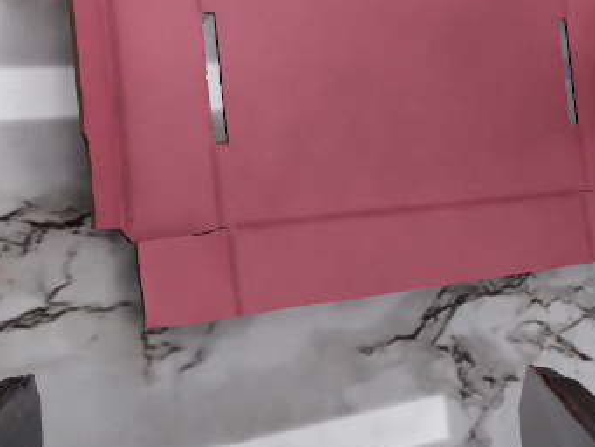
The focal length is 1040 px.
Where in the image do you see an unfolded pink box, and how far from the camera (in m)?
[400, 95], 0.294 m

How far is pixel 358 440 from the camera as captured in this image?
28.4cm

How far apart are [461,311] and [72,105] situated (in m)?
0.126

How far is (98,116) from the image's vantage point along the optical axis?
23.6 centimetres

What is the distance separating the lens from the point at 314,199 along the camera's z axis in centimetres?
27.9

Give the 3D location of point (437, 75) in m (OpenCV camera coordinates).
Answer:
(0.041, -0.043, 0.300)

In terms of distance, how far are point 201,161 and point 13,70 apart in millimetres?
50

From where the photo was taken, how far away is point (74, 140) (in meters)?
0.252

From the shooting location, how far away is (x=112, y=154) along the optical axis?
246mm

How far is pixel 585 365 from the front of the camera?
1.063 ft

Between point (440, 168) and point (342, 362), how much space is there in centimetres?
6.3

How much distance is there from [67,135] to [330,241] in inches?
2.94

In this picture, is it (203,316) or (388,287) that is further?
(388,287)

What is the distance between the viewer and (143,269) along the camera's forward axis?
24.9cm

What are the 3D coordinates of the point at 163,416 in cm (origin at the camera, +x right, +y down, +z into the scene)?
(-3.2, 4.7, 25.9)

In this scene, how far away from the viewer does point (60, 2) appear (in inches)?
9.90
